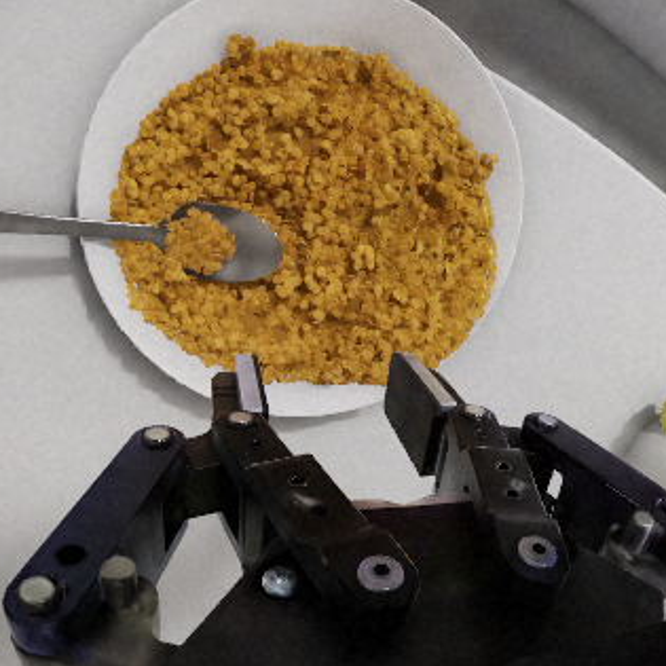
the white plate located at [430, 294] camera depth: 23.4cm
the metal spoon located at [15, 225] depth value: 17.9cm
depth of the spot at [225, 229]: 21.1cm
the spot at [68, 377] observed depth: 23.6cm
